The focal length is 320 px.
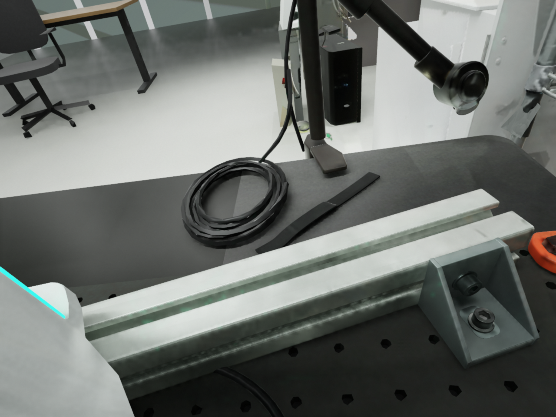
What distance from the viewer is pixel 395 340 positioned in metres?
0.17

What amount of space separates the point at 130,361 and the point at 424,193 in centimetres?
25.3

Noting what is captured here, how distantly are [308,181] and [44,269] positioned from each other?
9.86 inches

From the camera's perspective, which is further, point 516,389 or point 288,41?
point 288,41

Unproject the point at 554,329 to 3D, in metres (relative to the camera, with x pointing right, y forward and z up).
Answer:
(0.144, 0.166, -0.063)

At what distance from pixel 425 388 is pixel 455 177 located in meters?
0.20

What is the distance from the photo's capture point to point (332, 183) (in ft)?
1.02

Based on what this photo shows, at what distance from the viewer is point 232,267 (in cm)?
17.9

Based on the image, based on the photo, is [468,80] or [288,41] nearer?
[468,80]

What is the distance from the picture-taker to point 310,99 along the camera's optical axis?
1.051ft

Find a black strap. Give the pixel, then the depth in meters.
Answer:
(350, 191), 0.294 meters

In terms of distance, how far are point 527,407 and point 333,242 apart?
0.371 ft

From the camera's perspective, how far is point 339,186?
12.01 inches

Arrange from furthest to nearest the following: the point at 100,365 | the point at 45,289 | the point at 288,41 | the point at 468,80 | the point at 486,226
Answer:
1. the point at 288,41
2. the point at 468,80
3. the point at 486,226
4. the point at 45,289
5. the point at 100,365

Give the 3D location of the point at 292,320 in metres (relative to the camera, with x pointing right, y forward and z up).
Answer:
(0.007, 0.163, -0.057)

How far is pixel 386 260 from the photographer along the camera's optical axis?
167mm

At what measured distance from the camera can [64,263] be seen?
279mm

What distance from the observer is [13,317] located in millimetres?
91
